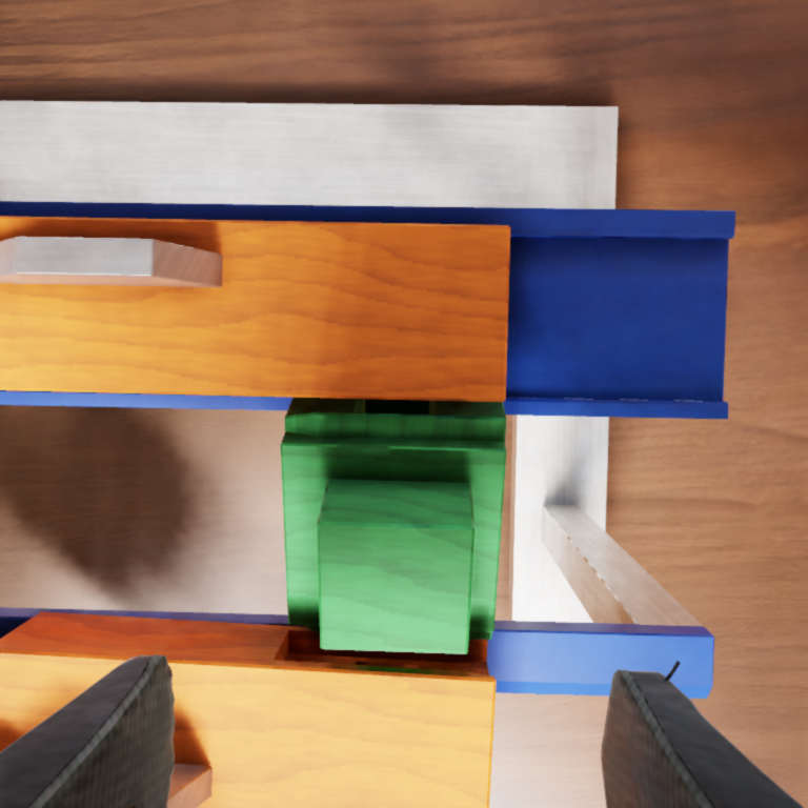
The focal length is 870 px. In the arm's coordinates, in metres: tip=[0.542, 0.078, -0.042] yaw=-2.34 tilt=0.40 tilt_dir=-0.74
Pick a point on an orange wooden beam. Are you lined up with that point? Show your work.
Orange wooden beam: pixel (335, 276)
Where the gripper would land: (399, 616)
Error right in the picture ~ -0.011 m
Error up in the picture ~ 0.050 m
Picture right, in the arm's axes = (cos(yaw), sin(yaw)) = (cos(-2.34), sin(-2.34)) = (-0.696, -0.718)
Picture up, in the arm's axes = (-sin(yaw), cos(yaw)) = (0.718, -0.696)
Move = error right * picture right + error up * picture up = -0.011 * (-0.696, -0.718) + 0.050 * (0.718, -0.696) = (0.044, -0.027) m
Goal = tip + move = (0.542, 0.078) + (0.044, -0.027) = (0.586, 0.051) m
Distance to move = sqrt(0.044**2 + (-0.027)**2) = 0.052 m
Lined up (within 0.02 m)? 0.052 >= 0.02, so no
